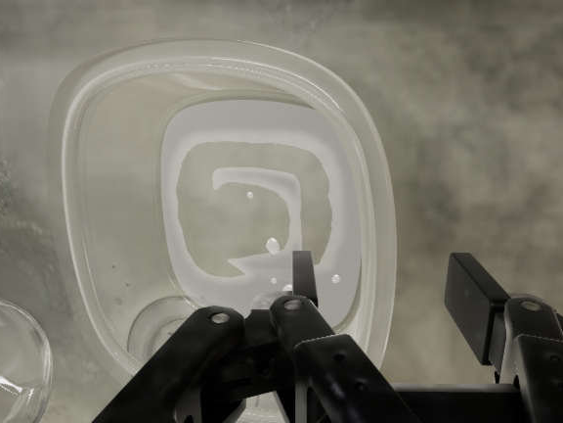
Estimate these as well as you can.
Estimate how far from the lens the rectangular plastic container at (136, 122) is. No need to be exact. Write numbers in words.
twenty-four centimetres

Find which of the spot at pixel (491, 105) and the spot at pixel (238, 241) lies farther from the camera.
the spot at pixel (238, 241)

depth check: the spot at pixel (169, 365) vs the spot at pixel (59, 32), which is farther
the spot at pixel (59, 32)

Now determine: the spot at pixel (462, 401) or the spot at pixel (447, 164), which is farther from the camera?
the spot at pixel (447, 164)

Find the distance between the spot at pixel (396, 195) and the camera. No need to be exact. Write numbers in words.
twenty-two centimetres

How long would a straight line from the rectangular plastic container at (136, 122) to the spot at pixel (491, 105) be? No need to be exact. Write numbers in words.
seventeen centimetres

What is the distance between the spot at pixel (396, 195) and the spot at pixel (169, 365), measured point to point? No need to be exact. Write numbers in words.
fifteen centimetres

